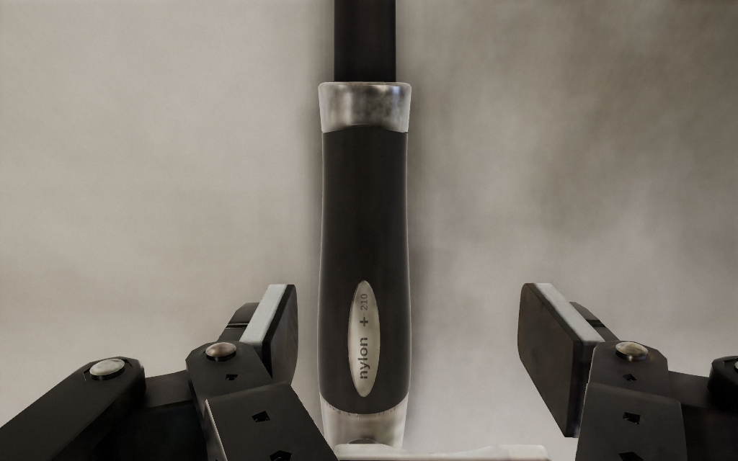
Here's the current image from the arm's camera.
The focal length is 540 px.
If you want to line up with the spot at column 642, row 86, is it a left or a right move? right
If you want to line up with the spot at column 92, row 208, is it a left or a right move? left
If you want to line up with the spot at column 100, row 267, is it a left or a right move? left
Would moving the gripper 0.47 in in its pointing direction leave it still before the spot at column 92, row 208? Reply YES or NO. YES
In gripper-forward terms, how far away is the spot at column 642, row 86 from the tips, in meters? around 0.032 m
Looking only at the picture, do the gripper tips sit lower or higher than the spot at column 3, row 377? higher
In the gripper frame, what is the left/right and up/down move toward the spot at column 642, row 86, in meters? 0.074 m right and 0.062 m up
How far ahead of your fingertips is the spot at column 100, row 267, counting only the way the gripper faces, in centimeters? around 2.6 cm
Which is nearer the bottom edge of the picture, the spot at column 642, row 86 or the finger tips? the finger tips
